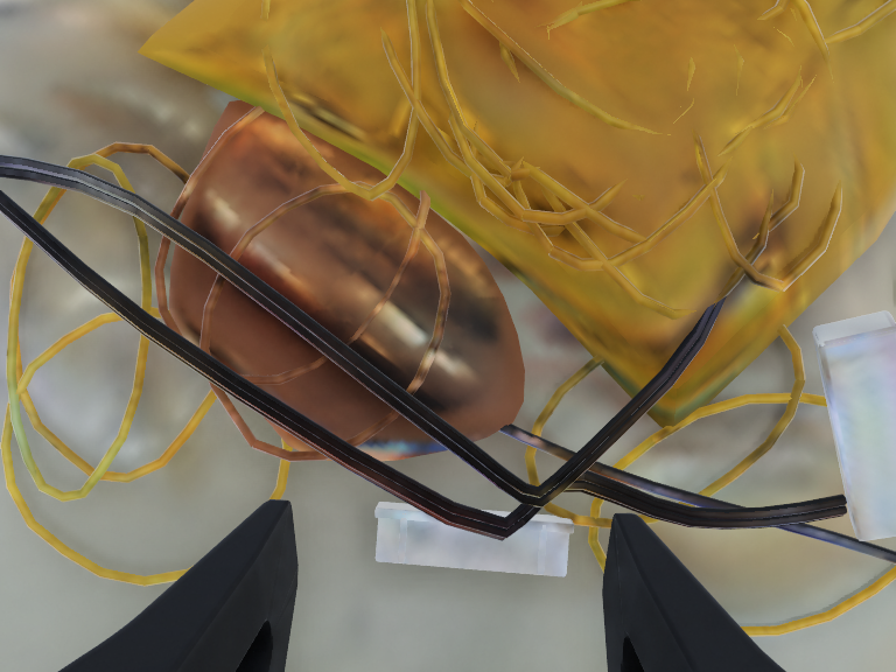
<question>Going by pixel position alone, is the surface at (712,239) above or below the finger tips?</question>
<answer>Above.</answer>
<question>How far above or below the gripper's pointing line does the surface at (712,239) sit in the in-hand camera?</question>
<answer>34 mm up.</answer>
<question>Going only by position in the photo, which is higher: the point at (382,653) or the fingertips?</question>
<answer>The fingertips.</answer>
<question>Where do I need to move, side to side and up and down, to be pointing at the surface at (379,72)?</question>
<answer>11 mm left and 52 mm up.</answer>
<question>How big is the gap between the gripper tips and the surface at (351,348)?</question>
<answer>About 30 mm.</answer>
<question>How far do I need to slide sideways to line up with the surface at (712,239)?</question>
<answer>33 mm right.</answer>
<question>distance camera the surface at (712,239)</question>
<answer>About 111 mm.</answer>
